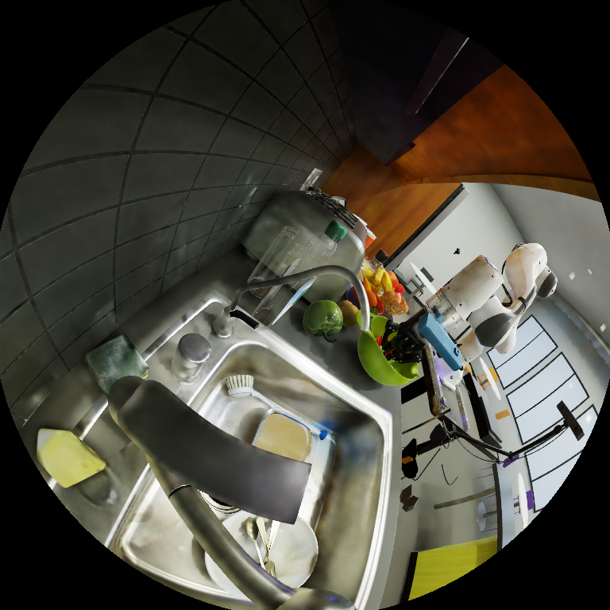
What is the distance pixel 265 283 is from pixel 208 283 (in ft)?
0.644

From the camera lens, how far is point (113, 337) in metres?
0.214

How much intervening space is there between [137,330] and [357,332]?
21.32 inches

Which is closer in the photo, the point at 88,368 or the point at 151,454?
the point at 151,454

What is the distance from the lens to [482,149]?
0.545ft

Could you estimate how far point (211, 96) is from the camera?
112mm

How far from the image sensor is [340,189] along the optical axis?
0.926 m

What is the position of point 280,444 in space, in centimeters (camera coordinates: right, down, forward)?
(-4.7, 27.0, 35.7)

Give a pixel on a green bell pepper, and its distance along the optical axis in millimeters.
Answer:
(321, 325), 436 millimeters

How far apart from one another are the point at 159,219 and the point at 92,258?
8.8cm

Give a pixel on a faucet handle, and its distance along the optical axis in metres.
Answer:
[249,477], 0.072 metres

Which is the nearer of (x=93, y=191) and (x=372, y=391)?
(x=93, y=191)

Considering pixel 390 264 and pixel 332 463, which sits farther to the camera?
pixel 390 264

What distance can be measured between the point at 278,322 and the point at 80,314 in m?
0.355

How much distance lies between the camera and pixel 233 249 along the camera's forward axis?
0.509m

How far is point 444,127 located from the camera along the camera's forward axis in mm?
197

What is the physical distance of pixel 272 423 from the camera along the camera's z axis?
377 millimetres

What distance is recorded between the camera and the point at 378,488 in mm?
294

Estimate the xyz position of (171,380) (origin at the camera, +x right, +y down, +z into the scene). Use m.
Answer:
(-0.179, 0.101, 0.241)
